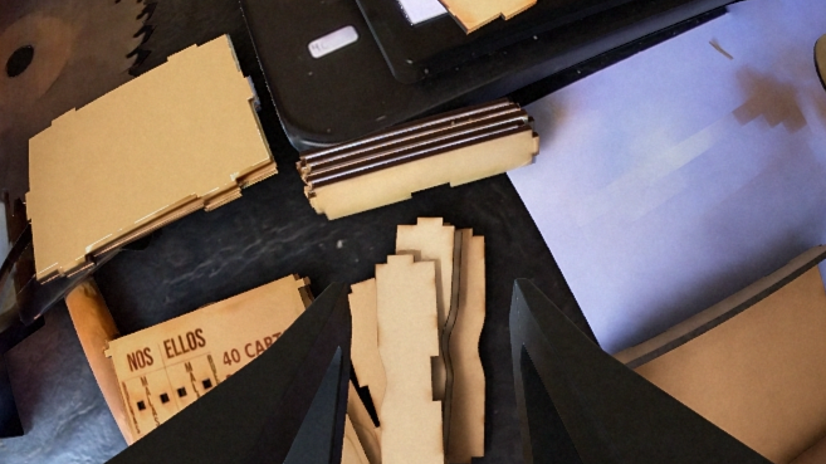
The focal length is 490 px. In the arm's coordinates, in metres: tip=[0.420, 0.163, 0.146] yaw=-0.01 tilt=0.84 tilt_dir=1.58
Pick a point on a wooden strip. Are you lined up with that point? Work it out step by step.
Wooden strip: pixel (462, 361)
Going straight down, the gripper lands at: (433, 310)
Error right in the image: about 0.010 m
Error up in the image: about -0.019 m
Image right, in the arm's axes = (cos(yaw), sin(yaw)) = (cos(-0.01), sin(-0.01)) = (1.000, -0.010)
Image up, in the arm's axes = (-sin(yaw), cos(yaw)) = (0.010, 1.000)
Move = error right * image right + error up * image up = 0.010 * (1.000, -0.010) + (-0.019) * (0.010, 1.000) = (0.010, -0.019) m
New position = tip + move = (0.420, 0.163) + (0.010, -0.019) = (0.430, 0.144) m
Distance to move = sqrt(0.010^2 + (-0.019)^2) = 0.021 m
Lined up (within 0.02 m)? 0.021 >= 0.02, so no
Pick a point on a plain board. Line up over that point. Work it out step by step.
Plain board: pixel (211, 116)
Going straight down, the gripper lands at: (433, 310)
Error right in the image: about -0.093 m
Error up in the image: about 0.078 m
Image right, in the arm's axes = (cos(yaw), sin(yaw)) = (cos(-0.01), sin(-0.01)) = (1.000, -0.010)
Image up, in the arm's axes = (-sin(yaw), cos(yaw)) = (0.010, 1.000)
Move = error right * image right + error up * image up = -0.093 * (1.000, -0.010) + 0.078 * (0.010, 1.000) = (-0.092, 0.079) m
New position = tip + move = (0.420, 0.163) + (-0.092, 0.079) = (0.328, 0.242) m
Distance to move = sqrt((-0.092)^2 + 0.079^2) = 0.121 m
Lined up before the move (within 0.02 m)? 0.121 >= 0.02, so no
